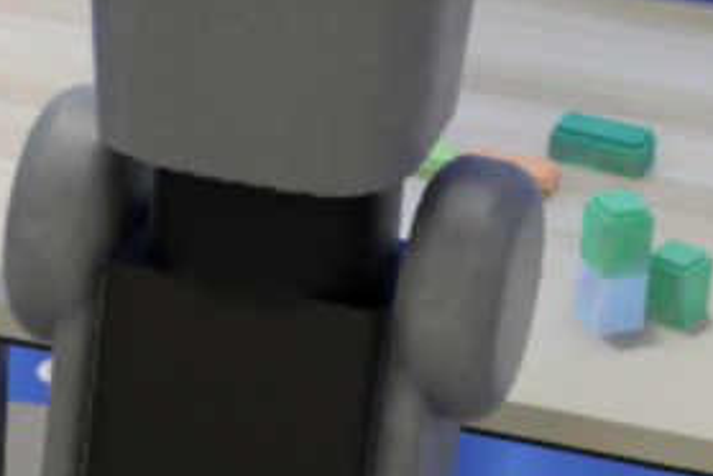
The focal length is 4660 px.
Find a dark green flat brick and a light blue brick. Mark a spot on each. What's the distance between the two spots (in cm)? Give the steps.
Dark green flat brick: pixel (601, 154), depth ≈ 300.0 cm
Light blue brick: pixel (594, 303), depth ≈ 280.3 cm
Difference across the image ≈ 10.3 cm
Depth difference = 300.0 − 280.3 = 19.7 cm
Total distance = √(difference across the image² + depth difference²) = √(10.3² + 19.7²) = 22.2 cm
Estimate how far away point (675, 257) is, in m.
2.813
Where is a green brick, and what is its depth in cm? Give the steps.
Pixel: (614, 244)
Edges: (617, 190), (617, 276)
Apparent span = 276 − 190 = 86 px
Real span ≈ 5.2 cm
Depth = focal length × real span ÷ apparent span = 4660 × 5.2 ÷ 86 = 281.8 cm
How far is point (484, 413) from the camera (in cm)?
248.7
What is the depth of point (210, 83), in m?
2.357
